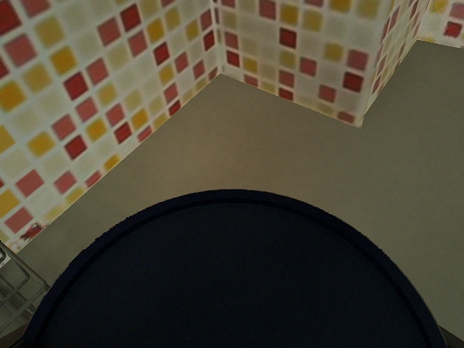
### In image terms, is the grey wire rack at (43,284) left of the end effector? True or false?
true

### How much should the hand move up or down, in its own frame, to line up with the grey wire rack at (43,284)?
8.4 cm down

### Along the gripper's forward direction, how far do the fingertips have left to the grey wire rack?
approx. 12.1 cm

